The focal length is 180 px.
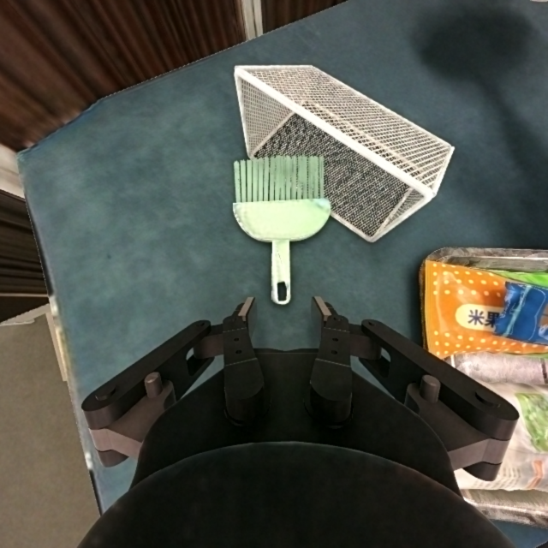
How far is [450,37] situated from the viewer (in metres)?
0.262

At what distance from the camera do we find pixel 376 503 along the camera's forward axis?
0.060 ft

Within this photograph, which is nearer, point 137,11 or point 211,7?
point 137,11

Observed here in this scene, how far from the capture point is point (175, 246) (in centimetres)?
23.0

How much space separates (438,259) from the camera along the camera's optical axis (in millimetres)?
196

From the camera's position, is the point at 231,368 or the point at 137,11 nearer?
the point at 231,368

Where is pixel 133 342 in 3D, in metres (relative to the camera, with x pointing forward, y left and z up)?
(0.214, 0.171, -0.083)

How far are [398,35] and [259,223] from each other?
0.369 meters

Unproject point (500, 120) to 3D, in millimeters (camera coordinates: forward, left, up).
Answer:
(238, -306, 208)

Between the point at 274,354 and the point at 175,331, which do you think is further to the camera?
the point at 175,331

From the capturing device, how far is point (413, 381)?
0.073 m

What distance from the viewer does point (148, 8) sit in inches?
10.13

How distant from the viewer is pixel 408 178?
0.127 metres

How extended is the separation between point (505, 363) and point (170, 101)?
0.547m

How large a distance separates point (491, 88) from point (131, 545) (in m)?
0.485

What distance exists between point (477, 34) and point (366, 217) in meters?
0.338

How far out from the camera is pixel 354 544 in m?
0.016
